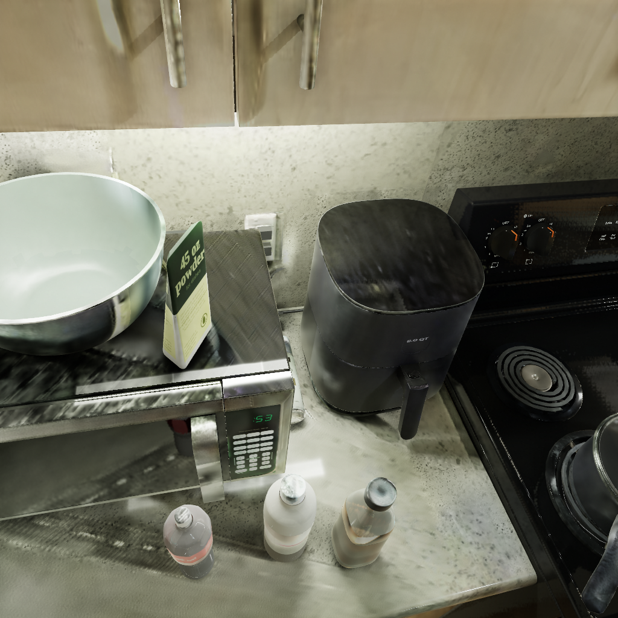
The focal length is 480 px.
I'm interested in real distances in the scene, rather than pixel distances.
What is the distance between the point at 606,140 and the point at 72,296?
0.976m

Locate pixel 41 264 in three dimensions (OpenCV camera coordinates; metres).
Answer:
(-0.383, -0.065, 0.694)

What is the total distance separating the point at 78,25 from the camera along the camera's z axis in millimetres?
341

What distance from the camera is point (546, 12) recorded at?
1.338 ft

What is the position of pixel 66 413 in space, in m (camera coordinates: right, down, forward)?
(-0.281, 0.121, 0.560)

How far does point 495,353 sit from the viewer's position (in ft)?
3.165

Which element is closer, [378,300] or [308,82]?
[308,82]

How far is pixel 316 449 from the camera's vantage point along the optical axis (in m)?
0.856

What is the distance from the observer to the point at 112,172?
74.6 centimetres

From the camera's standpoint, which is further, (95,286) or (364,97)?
(95,286)

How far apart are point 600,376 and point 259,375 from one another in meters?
0.725

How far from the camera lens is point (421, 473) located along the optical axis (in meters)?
0.844

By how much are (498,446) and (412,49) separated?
26.01 inches

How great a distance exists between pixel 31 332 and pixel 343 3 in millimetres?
430

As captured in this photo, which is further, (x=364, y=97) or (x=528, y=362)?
(x=528, y=362)

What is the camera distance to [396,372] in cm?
81.3

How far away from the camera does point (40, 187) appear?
661 millimetres
